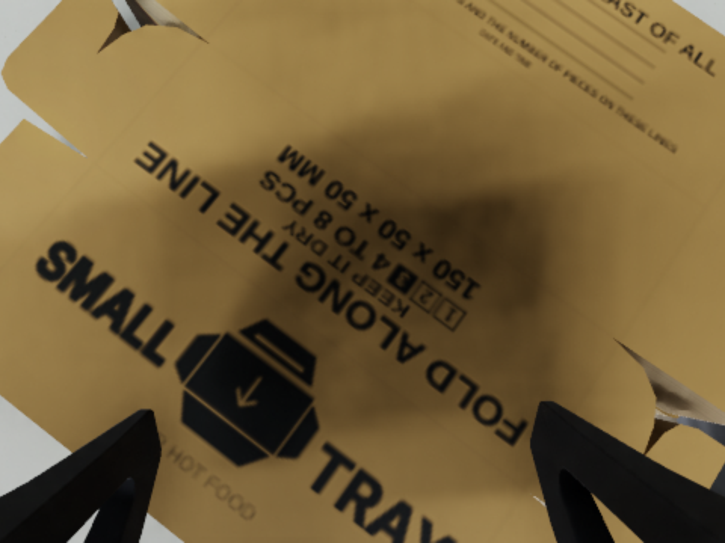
What's the camera depth reading for point (x=500, y=174) (millimetres)? Digits only.
Answer: 149
How far away does point (x=209, y=439) sit from the point where this was shot (millimetres)? Digits only.
Answer: 132
For this image, determine the depth of point (x=271, y=103). (Unit: millimetres) Digits only.
Answer: 147
the camera and point (x=219, y=415) less than 300 mm apart?
Answer: Yes.
how far away is point (x=348, y=165) from the camera in this shot
(Unit: millimetres) Digits only.
Answer: 146
